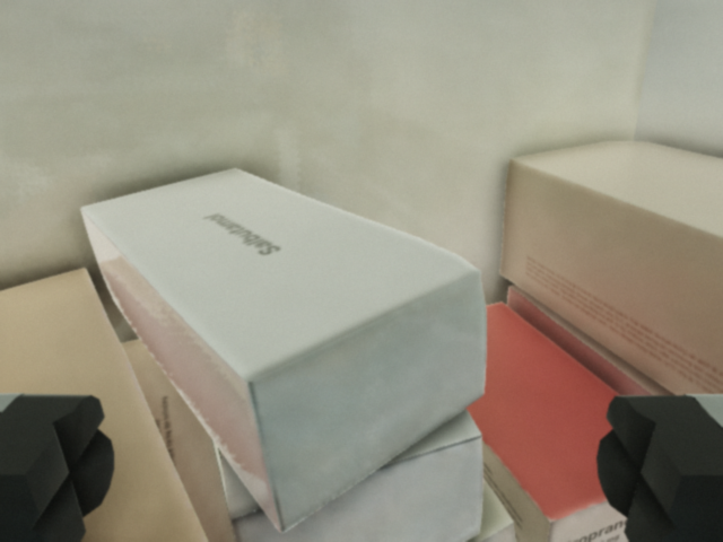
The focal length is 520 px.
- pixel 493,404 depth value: 7.4 in
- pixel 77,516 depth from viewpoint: 2.8 in
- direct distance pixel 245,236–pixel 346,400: 2.3 in
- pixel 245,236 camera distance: 5.3 in
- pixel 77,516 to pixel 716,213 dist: 7.3 in
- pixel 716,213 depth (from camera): 6.4 in
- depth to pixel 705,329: 6.2 in
